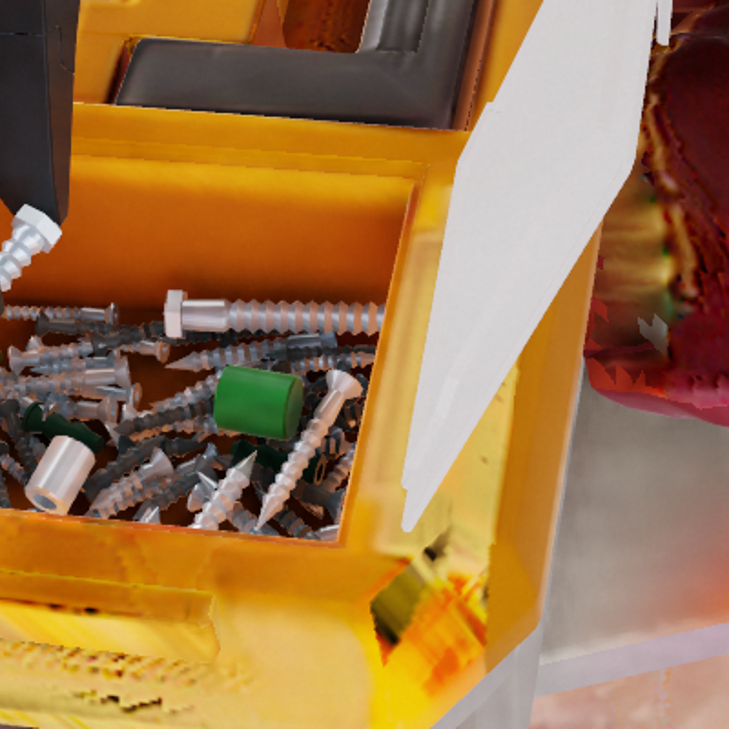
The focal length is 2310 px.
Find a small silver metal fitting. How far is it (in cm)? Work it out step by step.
Position in the image: (61, 472)
Endpoints: (41, 508), (79, 441)
Apparent size = sqrt((79 - 41)^2 + (508 - 441)^2) = 77 px
Actual size ≈ 1.8 cm
Depth = focal length * actual size / apparent size = 2310 * 1.8 / 77 = 54.0 cm
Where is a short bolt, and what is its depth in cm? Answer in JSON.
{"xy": [15, 252], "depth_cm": 46.8}
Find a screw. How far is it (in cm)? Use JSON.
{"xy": [226, 496], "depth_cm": 50.8}
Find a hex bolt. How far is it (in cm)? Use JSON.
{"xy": [190, 310], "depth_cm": 53.6}
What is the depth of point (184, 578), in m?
0.450
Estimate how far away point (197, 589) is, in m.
0.449
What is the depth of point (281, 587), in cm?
44.5
